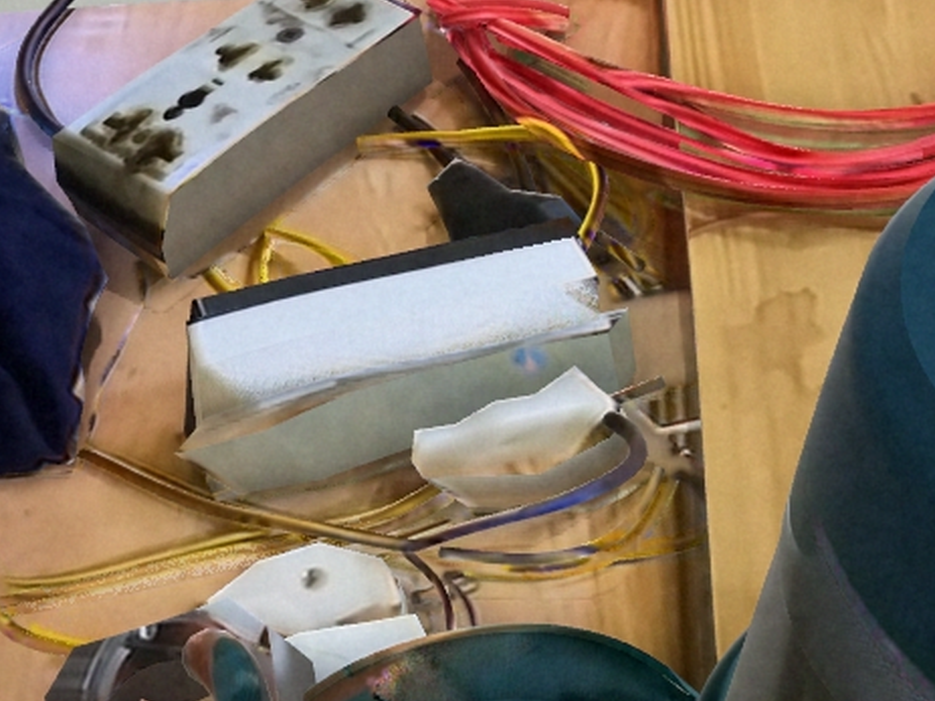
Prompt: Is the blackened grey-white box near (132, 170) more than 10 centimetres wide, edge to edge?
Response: no

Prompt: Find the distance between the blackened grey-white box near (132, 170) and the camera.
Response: 54.9 centimetres

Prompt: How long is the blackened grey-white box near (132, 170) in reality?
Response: 11.6 centimetres

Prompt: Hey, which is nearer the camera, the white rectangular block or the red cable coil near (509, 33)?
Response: the white rectangular block

